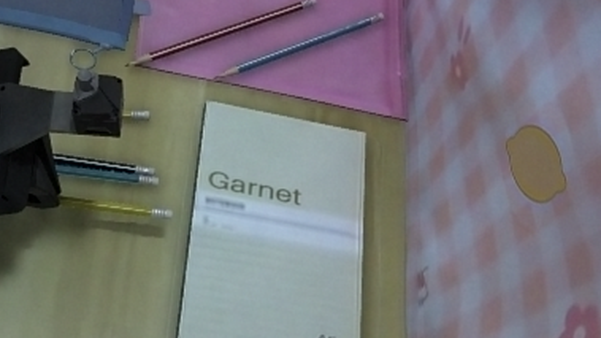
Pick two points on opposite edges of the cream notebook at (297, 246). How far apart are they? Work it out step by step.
True size ≈ 13.7 cm
Endpoints: (188, 233), (362, 254)
Size in pixels = √((362 − 188)² + (254 − 233)²) = 175 px
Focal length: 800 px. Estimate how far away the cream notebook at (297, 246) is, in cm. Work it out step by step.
Distance = focal length × true size / size in pixels = 800 × 13.7 / 175 = 62.6 cm
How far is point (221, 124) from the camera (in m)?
0.631
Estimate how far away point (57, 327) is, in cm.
55.3
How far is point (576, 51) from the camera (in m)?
0.467
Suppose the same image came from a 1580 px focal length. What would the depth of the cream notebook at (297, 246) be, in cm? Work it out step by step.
Distance = focal length × true size / size in pixels = 1580 × 13.7 / 175 = 123.7 cm
